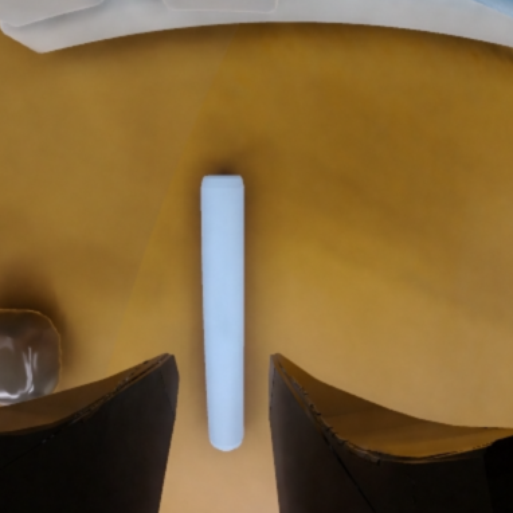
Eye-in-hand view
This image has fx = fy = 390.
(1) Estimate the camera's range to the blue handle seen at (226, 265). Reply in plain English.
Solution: Looks like 122 millimetres.
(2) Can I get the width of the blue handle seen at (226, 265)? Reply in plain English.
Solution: Just about 13 millimetres.
